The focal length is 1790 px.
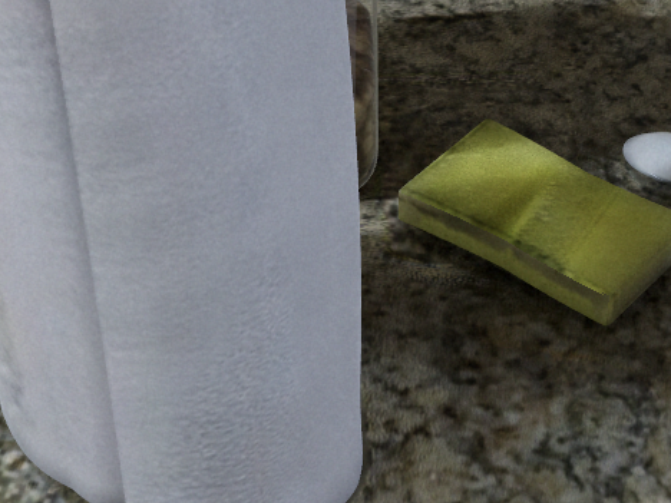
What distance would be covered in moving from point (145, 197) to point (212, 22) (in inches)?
2.49

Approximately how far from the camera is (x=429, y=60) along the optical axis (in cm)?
92.5

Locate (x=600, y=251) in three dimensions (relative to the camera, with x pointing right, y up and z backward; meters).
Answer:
(0.116, 0.000, -0.786)

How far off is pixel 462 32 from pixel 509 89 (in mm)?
55

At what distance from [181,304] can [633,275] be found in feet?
0.813

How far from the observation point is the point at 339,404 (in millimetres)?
683

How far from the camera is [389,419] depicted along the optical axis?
740 mm

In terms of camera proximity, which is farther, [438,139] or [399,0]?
[399,0]

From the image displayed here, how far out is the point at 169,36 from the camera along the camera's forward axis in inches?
21.80

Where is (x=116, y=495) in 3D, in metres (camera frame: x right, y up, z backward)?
(-0.086, -0.096, -0.699)

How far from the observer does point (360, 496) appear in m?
0.709

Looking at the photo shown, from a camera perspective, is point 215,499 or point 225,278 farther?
point 215,499

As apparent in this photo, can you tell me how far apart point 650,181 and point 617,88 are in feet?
0.242

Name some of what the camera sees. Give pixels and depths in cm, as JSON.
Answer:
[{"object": "white paper towel roll", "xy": [204, 103], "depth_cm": 57.1}, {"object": "yellow green sponge", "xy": [565, 250], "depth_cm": 78.6}]

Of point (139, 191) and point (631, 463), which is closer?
point (139, 191)

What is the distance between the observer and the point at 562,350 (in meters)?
0.768

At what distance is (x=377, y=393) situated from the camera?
2.463 feet

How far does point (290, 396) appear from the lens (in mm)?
653
